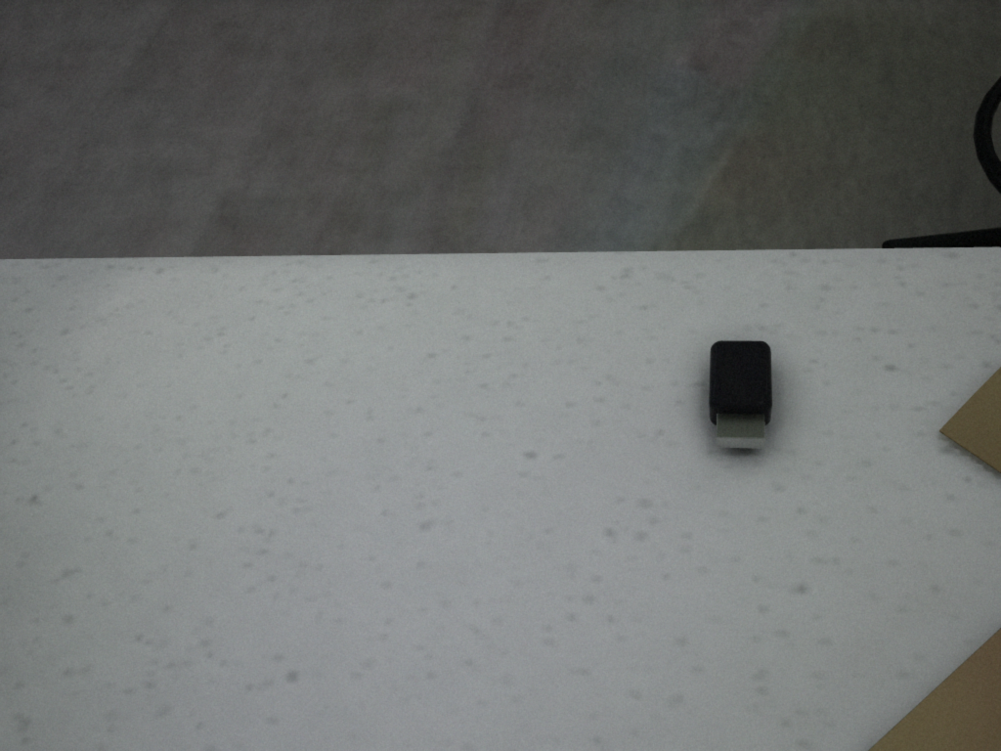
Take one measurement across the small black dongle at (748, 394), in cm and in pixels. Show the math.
Actual size ≈ 1.6 cm
Opposite edges: (708, 394), (772, 394)
Size in pixels = 772 − 708 = 64 px
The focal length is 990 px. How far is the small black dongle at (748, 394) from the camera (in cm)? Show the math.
Distance from the camera = focal length × actual size / size in pixels = 990 × 1.6 / 64 = 24.8 cm
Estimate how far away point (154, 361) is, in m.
0.317
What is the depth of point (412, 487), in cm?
26.6
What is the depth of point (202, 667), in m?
0.241
